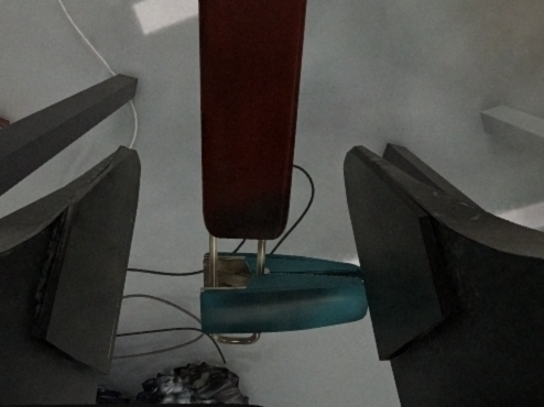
Going straight from the surface at (332, 372) to the surface at (447, 2) covers 38 in.
As far as I can tell, the surface at (88, 103) is 25 in from the camera.
The surface at (43, 68) lies at a distance from the surface at (1, 234) of about 39 in.
The distance from the camera to the surface at (332, 372) exceeds that to the surface at (226, 15) by 46 in.
Looking through the camera, the surface at (43, 68) is about 36 in away.
Comparing how far the surface at (1, 234) and the surface at (198, 133) are from the camera, the farther is the surface at (198, 133).
The straight-line distance between the surface at (198, 133) and the surface at (88, 103) is 14 in.
